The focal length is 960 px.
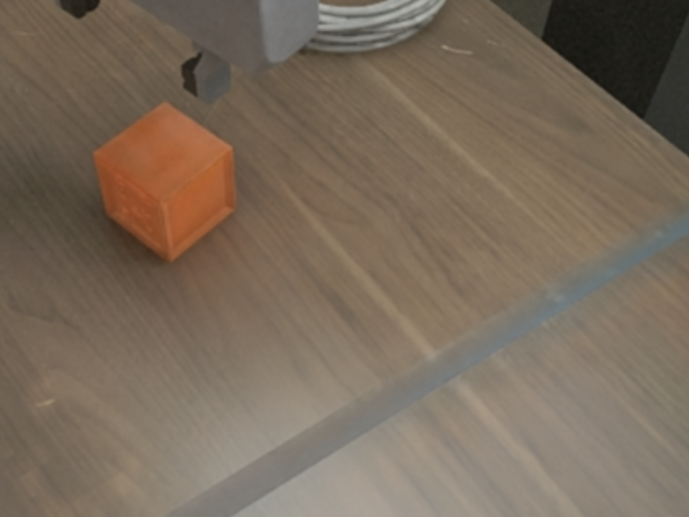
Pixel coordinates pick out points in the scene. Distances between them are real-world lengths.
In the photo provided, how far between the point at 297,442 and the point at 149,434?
0.240 ft

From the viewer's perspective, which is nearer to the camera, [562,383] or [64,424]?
[64,424]

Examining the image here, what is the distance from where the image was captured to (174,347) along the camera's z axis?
1.633 ft

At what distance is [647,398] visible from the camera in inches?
19.55

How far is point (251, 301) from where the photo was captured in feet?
1.700

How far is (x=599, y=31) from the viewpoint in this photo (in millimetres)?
939

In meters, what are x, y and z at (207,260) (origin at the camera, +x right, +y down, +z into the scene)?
(-0.077, 0.001, 0.533)

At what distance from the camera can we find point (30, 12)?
65.4cm

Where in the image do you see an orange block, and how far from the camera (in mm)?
(167, 170), 502 mm

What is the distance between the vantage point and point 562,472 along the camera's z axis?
0.469 m

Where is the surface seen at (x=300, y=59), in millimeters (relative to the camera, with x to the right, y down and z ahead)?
(-30, -132, 637)

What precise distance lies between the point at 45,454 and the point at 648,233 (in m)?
0.355

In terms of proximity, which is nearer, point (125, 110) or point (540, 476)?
point (540, 476)

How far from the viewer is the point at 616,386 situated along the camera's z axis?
50.0 cm

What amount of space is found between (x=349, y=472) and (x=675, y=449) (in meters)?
0.161

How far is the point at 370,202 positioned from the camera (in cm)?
56.6

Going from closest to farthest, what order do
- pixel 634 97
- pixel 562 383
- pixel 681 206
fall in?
pixel 562 383
pixel 681 206
pixel 634 97

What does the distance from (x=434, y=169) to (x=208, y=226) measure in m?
0.142
